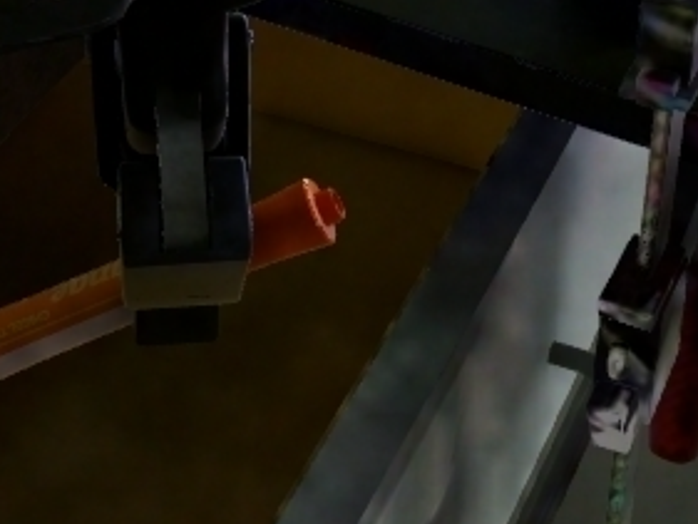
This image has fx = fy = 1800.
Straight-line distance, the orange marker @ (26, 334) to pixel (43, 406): 19.2 centimeters.
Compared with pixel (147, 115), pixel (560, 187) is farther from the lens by 22.2 centimeters.
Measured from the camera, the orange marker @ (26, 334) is 47.2 centimeters away.
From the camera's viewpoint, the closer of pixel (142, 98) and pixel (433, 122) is pixel (142, 98).
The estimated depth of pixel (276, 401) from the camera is 66.3 centimeters.
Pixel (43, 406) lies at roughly 65.9 centimeters from the camera.
